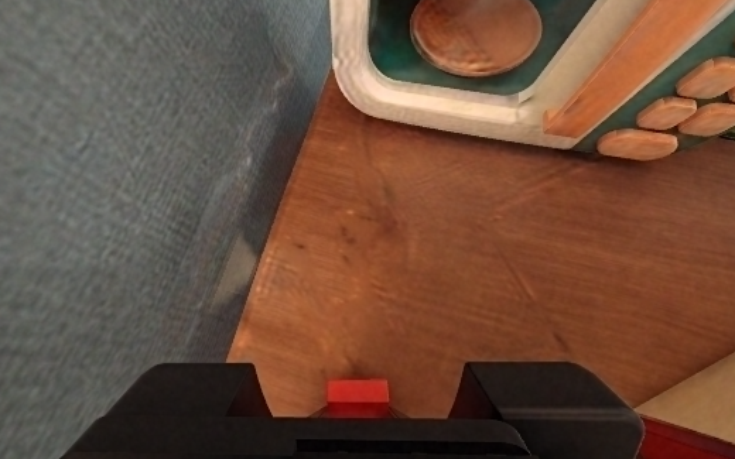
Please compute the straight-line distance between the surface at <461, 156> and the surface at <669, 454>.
About 7.0 in apart.

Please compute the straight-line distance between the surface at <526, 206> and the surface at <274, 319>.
Straight line: 6.9 in.

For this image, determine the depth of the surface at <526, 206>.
I'd say 7.8 in.

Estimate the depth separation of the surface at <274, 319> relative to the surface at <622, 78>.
Around 1.2 in, I think.

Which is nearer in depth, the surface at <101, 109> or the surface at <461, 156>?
Going with the surface at <101, 109>.

